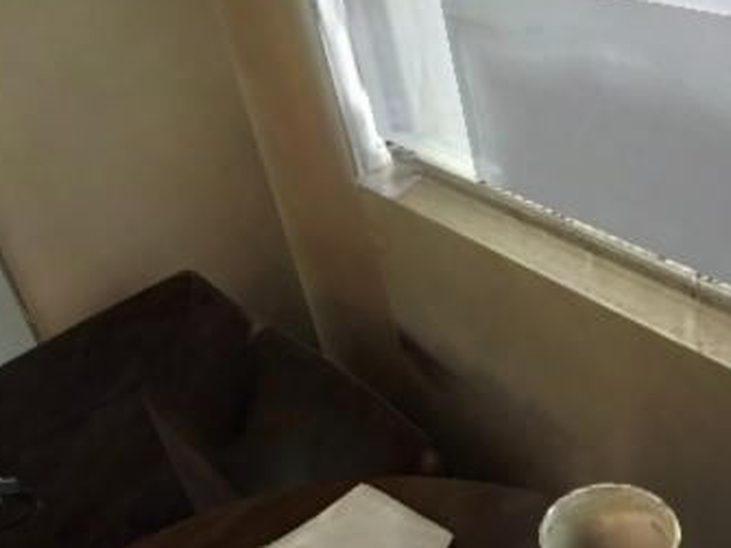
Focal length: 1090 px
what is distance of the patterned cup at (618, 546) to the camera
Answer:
about 0.79 metres
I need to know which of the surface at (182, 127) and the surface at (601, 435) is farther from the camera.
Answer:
the surface at (182, 127)
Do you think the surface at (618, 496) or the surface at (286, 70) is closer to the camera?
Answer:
the surface at (618, 496)
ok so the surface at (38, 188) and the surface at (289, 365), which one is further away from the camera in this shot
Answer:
the surface at (38, 188)
